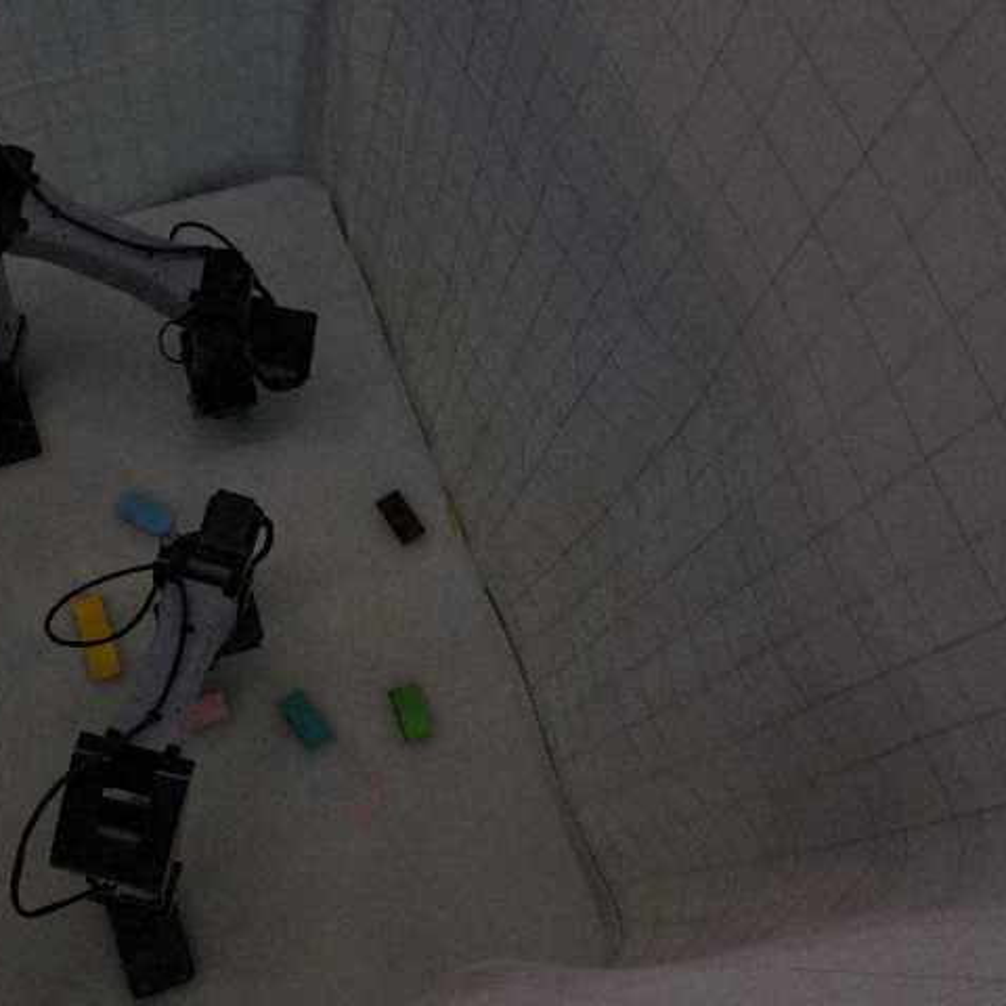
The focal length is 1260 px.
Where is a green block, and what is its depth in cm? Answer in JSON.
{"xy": [416, 719], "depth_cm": 143.1}
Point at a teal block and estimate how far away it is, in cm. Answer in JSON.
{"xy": [317, 734], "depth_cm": 141.3}
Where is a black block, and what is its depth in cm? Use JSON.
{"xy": [399, 516], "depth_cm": 151.2}
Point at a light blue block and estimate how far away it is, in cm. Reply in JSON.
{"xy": [151, 516], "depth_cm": 147.8}
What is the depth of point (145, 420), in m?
1.532
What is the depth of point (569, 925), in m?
1.385
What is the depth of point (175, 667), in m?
1.018
